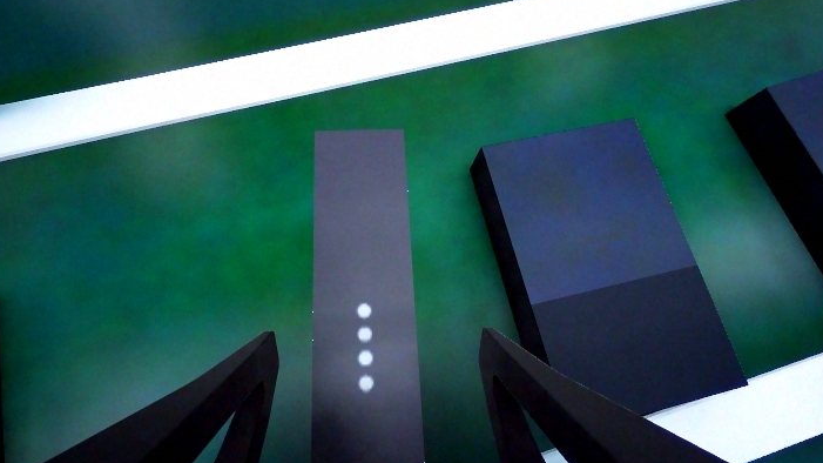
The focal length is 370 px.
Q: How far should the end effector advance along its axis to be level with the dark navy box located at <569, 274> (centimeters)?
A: About 8.7 cm along the axis.
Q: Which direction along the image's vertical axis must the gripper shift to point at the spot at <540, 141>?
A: Up, in the camera frame.
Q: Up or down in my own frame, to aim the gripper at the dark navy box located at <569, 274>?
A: To aim directly at the dark navy box located at <569, 274>, the end effector must shift, in its own frame, down.
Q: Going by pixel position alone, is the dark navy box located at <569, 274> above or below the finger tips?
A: The dark navy box located at <569, 274> appears above the finger tips in the image.
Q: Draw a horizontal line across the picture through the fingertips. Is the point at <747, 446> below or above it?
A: The point at <747, 446> appears below the fingertips in the picture.
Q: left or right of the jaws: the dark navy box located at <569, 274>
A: Right, no doubt.
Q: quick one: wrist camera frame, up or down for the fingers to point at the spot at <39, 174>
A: It has to go up to point at the spot at <39, 174>.
